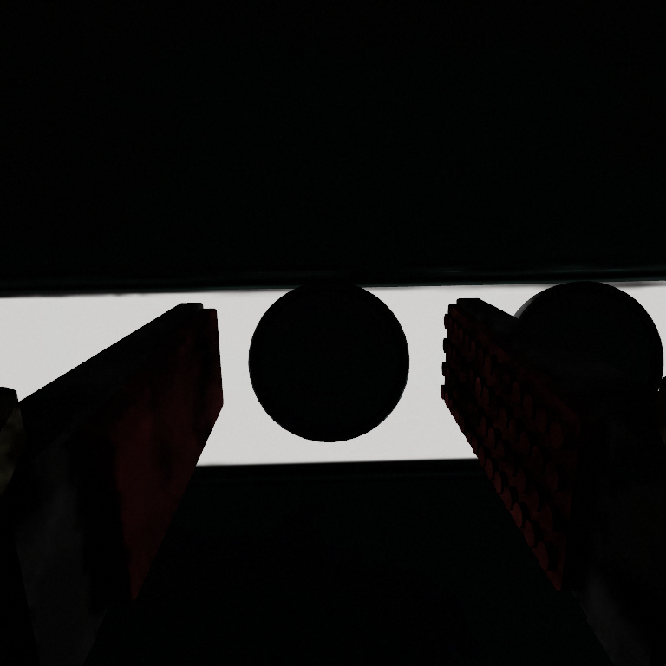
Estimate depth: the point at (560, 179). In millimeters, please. approx. 129 millimeters
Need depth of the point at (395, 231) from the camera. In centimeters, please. approx. 12.8 centimeters
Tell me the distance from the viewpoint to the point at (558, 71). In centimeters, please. approx. 12.9 centimeters
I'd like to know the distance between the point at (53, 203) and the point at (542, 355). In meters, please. approx. 0.117 meters
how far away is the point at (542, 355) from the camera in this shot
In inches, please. approx. 2.7 inches
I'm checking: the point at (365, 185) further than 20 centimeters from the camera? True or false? false
